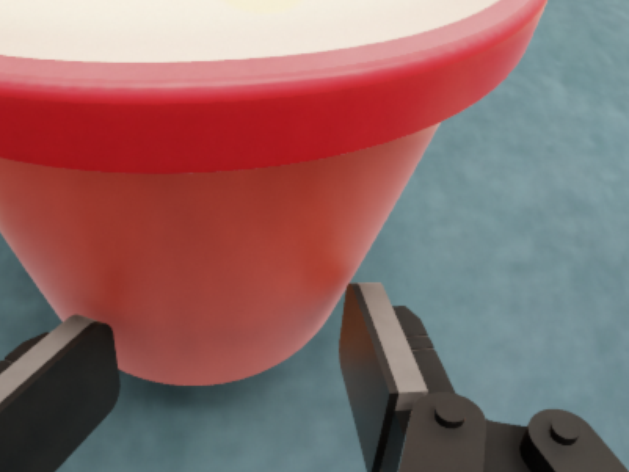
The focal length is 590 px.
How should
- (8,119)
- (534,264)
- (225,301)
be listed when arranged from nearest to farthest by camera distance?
(8,119) → (225,301) → (534,264)

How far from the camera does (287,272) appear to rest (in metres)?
0.10

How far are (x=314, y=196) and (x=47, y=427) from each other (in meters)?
0.06

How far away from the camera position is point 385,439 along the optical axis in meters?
0.10

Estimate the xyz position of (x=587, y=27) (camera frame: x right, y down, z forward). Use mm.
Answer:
(170, -126, 324)

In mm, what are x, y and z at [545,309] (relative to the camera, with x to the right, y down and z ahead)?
(87, 27, 211)

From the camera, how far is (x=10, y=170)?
2.72 inches

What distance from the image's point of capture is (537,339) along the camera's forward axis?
0.20 meters

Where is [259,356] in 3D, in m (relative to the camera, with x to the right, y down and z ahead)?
(-0.013, 0.028, 0.136)

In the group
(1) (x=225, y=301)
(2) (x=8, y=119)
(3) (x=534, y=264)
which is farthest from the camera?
(3) (x=534, y=264)

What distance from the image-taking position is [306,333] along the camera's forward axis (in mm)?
143

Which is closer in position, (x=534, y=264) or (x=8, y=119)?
(x=8, y=119)

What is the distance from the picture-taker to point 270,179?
0.07 metres

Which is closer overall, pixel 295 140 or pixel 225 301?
pixel 295 140

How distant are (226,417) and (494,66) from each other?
0.461 ft

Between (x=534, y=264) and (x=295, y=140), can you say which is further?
(x=534, y=264)

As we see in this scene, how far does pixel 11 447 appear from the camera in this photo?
0.08 meters

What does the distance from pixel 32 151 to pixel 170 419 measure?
136mm

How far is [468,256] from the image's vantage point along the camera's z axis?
21.9cm

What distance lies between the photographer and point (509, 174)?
24.5 centimetres

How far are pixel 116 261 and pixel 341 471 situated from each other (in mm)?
115

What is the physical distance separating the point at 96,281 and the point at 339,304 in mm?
117
